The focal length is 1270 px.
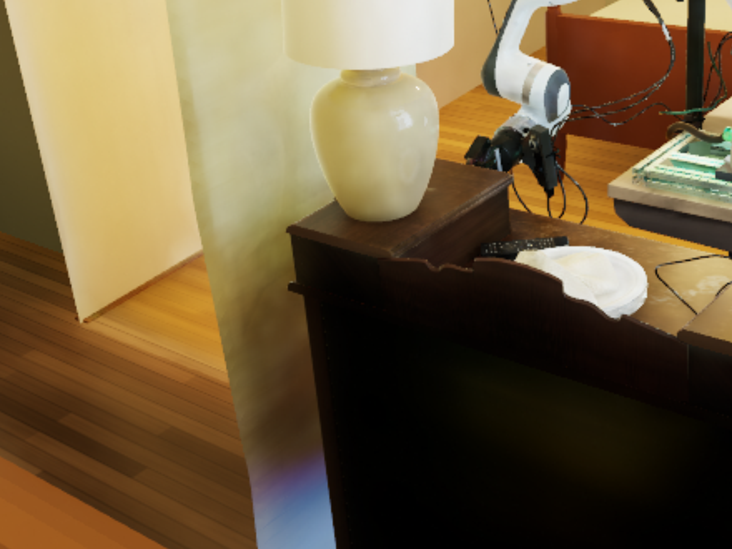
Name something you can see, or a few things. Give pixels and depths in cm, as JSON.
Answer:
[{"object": "cream table lamp", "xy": [383, 108], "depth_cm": 212.9}]

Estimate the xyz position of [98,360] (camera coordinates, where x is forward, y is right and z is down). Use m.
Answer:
(3.893, -0.825, 0.265)

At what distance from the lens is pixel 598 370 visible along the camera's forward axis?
195.7 centimetres

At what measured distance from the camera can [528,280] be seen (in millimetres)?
1960

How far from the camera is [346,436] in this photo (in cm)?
244.5

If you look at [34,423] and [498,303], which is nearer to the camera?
[498,303]

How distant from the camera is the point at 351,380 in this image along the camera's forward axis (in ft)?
7.759

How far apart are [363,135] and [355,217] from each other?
187mm

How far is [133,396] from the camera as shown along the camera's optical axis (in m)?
3.680

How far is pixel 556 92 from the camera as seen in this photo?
253.9 centimetres

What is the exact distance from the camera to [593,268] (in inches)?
85.40

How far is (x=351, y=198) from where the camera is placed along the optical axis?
7.298ft

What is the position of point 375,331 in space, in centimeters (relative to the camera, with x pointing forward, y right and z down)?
(226.6, 1.6, 10.2)

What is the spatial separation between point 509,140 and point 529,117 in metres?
0.079

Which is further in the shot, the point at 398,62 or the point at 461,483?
the point at 461,483

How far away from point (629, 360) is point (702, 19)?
3.712 feet

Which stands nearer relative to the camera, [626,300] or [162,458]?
[626,300]

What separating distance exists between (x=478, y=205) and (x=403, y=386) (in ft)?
1.170
